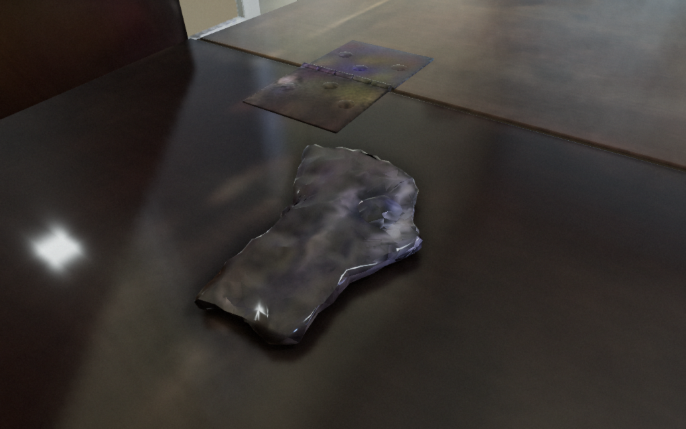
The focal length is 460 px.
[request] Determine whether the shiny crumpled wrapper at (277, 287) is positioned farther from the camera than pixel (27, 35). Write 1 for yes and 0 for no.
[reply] 0
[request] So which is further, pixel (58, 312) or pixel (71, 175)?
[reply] pixel (71, 175)
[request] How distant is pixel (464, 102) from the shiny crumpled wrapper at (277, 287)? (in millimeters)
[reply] 104
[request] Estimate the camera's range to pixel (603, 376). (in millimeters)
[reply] 85
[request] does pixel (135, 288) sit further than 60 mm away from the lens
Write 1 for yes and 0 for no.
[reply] 1
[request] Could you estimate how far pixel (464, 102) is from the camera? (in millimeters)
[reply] 164
